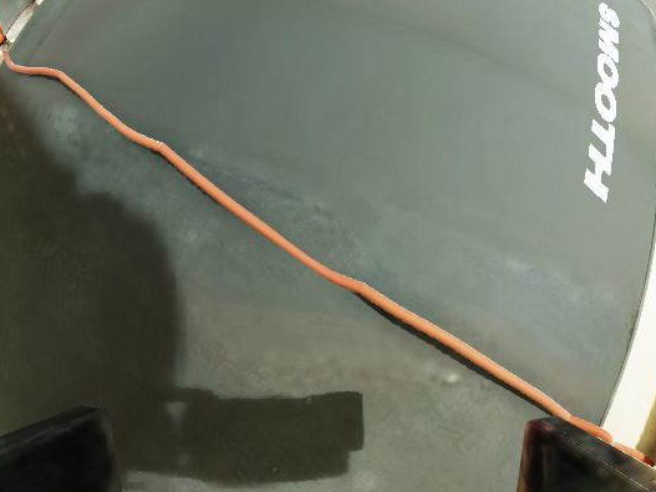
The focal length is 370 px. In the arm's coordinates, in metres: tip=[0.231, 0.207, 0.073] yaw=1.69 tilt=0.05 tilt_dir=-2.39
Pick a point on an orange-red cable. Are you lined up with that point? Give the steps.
Orange-red cable: pixel (497, 370)
Going straight down, the gripper lands at: (328, 399)
Error right in the picture ~ 0.058 m
Error up in the picture ~ 0.009 m
Picture right, in the arm's axes = (cos(yaw), sin(yaw)) = (cos(1.69), sin(1.69)) = (-0.119, 0.993)
Picture up, in the arm's axes = (-sin(yaw), cos(yaw)) = (-0.993, -0.119)
Move = error right * picture right + error up * picture up = 0.058 * (-0.119, 0.993) + 0.009 * (-0.993, -0.119) = (-0.016, 0.057) m
Goal = tip + move = (0.231, 0.207) + (-0.016, 0.057) = (0.215, 0.264) m
Length of the move = sqrt((-0.016)**2 + 0.057**2) = 0.059 m
Lined up (within 0.02 m)? 0.059 >= 0.02, so no
